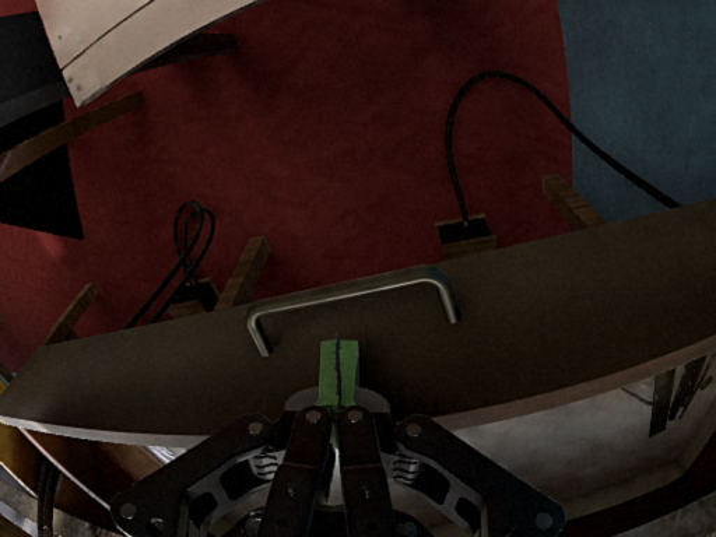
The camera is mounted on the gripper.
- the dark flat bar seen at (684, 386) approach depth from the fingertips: 4.9 cm
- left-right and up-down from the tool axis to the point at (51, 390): 24.8 cm left / 8.7 cm down
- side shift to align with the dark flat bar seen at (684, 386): 33.2 cm right
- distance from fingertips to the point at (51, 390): 26.5 cm
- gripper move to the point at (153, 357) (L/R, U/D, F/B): 13.3 cm left / 5.1 cm down / 4.8 cm forward
